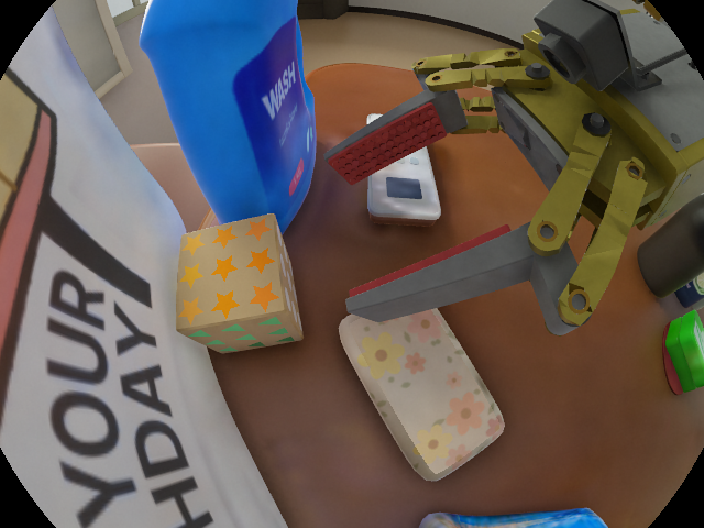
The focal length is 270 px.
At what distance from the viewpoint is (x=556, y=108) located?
0.221ft

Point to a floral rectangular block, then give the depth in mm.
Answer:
[431,388], 131 mm

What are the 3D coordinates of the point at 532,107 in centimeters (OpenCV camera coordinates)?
(6.6, -5.7, 7.3)

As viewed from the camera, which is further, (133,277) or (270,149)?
(270,149)

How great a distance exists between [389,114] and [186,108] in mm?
93

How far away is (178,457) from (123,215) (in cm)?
10.7

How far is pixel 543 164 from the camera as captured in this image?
0.076 m

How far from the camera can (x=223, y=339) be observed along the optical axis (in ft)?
0.421

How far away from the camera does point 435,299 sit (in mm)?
86

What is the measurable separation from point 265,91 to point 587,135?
13.3cm

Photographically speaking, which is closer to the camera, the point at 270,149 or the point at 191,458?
the point at 191,458

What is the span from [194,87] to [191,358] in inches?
4.88

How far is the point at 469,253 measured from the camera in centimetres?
7.3

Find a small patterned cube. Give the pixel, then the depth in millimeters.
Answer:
(231,300), 114 millimeters

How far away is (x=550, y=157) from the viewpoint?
0.069m

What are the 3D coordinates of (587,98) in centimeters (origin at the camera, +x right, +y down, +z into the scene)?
(8.7, -6.1, 6.0)

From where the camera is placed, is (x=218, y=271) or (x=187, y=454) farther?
(x=218, y=271)

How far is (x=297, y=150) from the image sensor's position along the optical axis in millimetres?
174

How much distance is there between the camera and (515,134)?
90 millimetres
